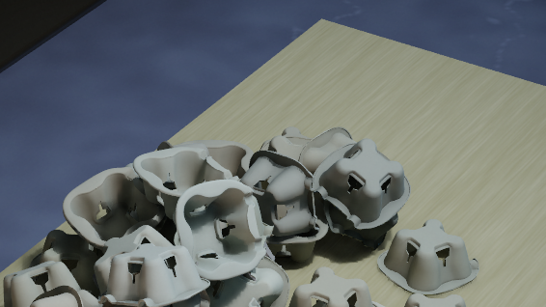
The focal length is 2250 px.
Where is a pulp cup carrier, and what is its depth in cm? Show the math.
Pixel: (328, 179)
Endpoints: (329, 154), (397, 212)
Span in the image = √((397 - 329)² + (212 - 154)²) = 89 px
Actual span ≈ 11.0 cm
Depth = focal length × actual span / span in the image = 2250 × 11.0 / 89 = 278.1 cm
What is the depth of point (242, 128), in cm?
298.2
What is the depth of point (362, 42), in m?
3.188
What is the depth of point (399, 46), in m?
3.180
